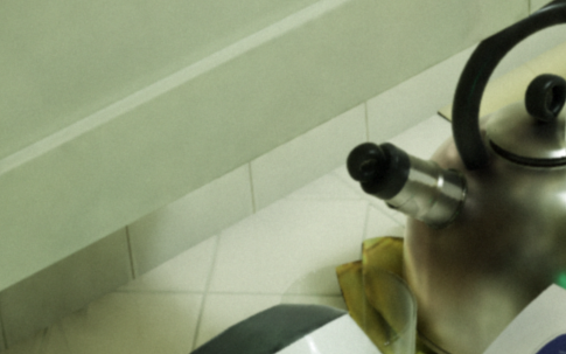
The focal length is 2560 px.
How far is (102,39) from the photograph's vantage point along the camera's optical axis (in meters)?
1.275

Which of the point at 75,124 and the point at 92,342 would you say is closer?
the point at 75,124

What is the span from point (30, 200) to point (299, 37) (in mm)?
175

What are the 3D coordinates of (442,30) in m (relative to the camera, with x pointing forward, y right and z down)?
(1.428, 0.089, -0.082)

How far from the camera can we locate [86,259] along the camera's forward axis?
1.795 metres

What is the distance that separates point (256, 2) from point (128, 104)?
90 millimetres

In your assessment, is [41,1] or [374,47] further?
[374,47]

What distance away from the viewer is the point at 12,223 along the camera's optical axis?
50.56 inches

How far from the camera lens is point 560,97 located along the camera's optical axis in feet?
5.573

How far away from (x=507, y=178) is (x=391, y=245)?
148 millimetres

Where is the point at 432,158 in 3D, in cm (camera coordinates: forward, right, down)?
(173.8, 10.2, -1.3)

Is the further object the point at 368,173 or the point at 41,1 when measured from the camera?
the point at 368,173

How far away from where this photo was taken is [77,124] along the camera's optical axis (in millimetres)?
1290

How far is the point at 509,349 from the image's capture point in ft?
5.002

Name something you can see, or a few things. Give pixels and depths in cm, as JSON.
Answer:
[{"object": "kettle lid", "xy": [545, 108], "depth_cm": 168.5}]

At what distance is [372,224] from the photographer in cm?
186.6

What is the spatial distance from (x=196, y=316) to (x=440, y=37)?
436 millimetres

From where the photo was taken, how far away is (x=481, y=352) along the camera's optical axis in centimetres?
170.1
